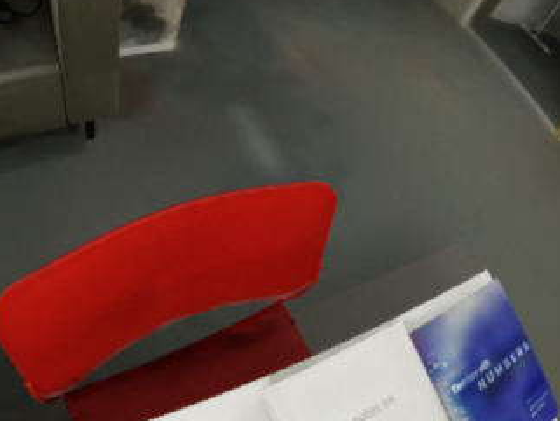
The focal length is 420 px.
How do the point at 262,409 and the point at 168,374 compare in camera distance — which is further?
the point at 168,374

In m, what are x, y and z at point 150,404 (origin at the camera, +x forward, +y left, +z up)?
(0.613, 0.212, -0.321)

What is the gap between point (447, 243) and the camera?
1.684 m

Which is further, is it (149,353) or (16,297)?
(149,353)

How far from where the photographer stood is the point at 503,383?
468 mm

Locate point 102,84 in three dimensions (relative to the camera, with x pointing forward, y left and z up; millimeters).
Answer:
(1134, 524, 390)

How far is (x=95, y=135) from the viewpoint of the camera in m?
1.394

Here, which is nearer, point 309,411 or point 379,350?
point 309,411

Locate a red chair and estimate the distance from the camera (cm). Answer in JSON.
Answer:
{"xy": [204, 243], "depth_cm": 53.8}

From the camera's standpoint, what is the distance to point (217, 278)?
0.605m

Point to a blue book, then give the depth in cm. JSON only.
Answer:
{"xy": [506, 395], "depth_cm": 46.0}

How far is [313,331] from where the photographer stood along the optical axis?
1.269 meters

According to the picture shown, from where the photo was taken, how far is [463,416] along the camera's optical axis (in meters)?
0.424

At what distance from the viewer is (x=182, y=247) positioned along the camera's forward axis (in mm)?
516

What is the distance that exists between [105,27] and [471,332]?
1072 mm

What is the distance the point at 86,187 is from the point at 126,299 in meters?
0.913

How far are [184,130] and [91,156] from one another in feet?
1.213

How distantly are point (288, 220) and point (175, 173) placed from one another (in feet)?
3.055

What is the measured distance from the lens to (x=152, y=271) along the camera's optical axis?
51.0 cm
